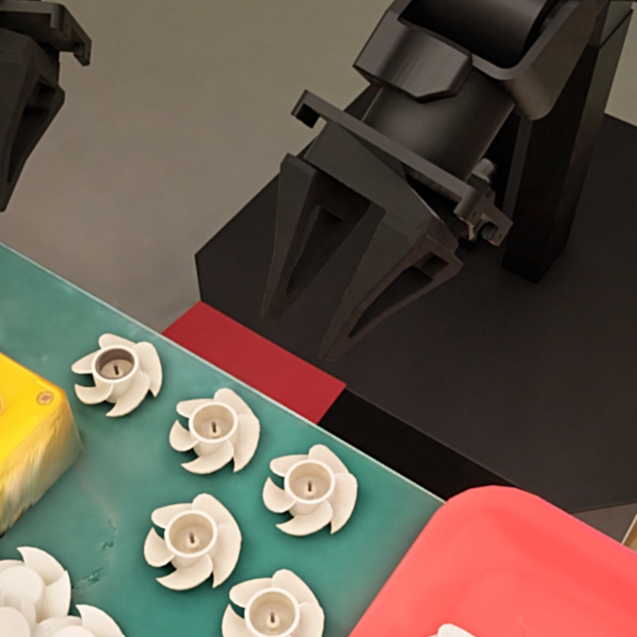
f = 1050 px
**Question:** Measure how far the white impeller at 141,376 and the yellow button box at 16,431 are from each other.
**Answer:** 8.1 cm

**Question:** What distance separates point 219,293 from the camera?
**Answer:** 127.0 cm

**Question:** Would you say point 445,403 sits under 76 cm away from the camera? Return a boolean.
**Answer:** false

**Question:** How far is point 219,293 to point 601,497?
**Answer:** 50.1 cm

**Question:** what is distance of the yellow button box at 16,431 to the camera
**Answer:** 49.4 cm

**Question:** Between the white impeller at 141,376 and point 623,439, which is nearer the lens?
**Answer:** the white impeller at 141,376

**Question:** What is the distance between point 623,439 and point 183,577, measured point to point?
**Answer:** 76.1 cm

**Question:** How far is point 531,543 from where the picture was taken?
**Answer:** 49.8 cm

